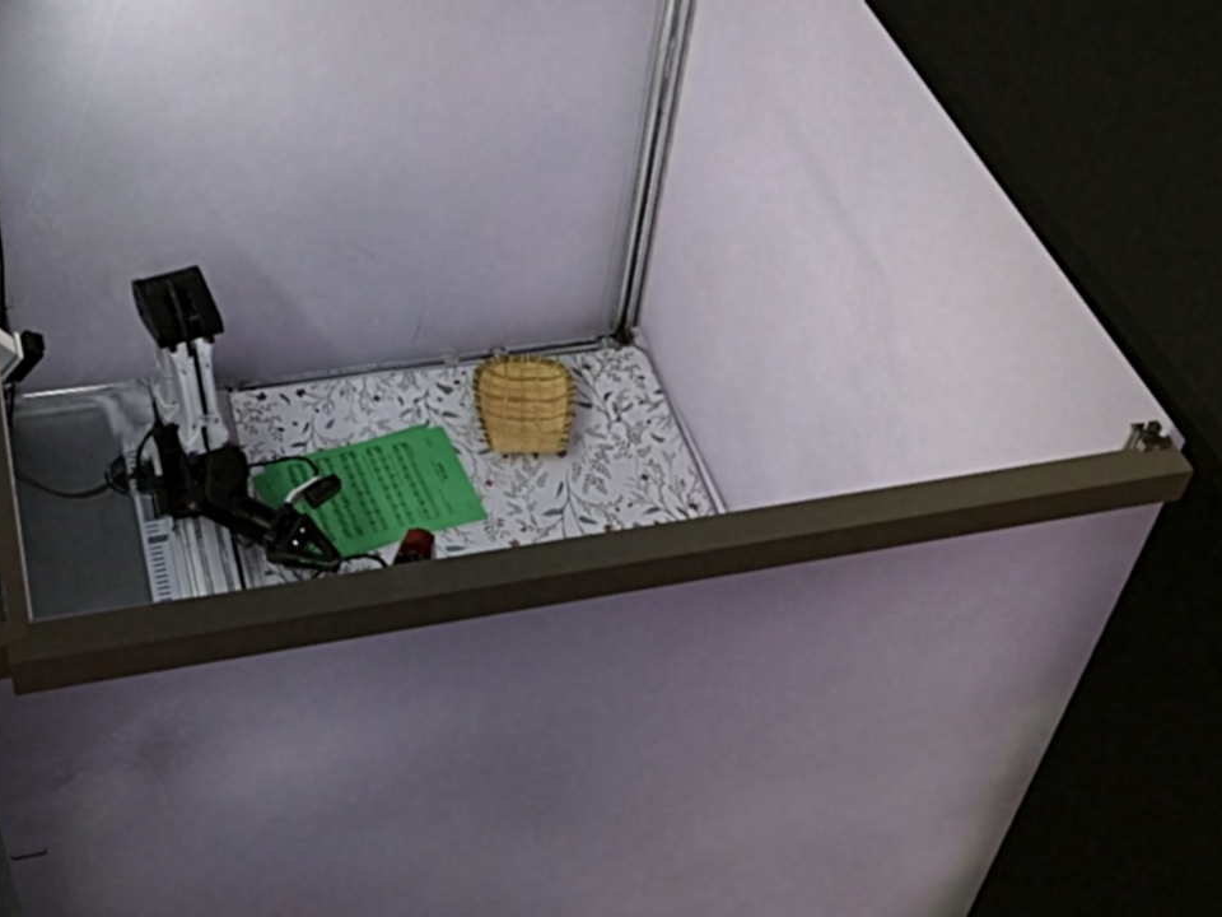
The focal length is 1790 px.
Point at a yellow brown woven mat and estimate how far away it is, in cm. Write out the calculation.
Location: (525, 404)
Edges: (473, 403), (573, 403)
Size in pixels = 573 - 473 = 100 px
True size ~ 16.2 cm
Depth = focal length * true size / size in pixels = 1790 * 16.2 / 100 = 290.0 cm
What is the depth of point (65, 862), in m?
1.647
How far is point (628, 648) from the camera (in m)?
1.638
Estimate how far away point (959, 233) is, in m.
1.996
